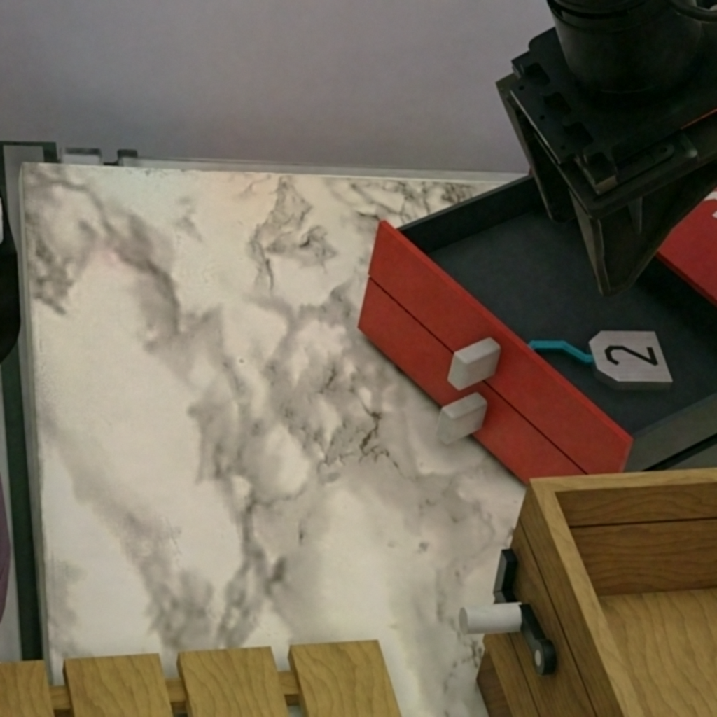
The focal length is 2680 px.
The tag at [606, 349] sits one hundred twenty-two centimetres from the camera.
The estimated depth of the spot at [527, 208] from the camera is one hundred thirty centimetres.
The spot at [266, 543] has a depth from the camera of one hundred seventeen centimetres.
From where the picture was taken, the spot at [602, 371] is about one hundred twenty-one centimetres away.
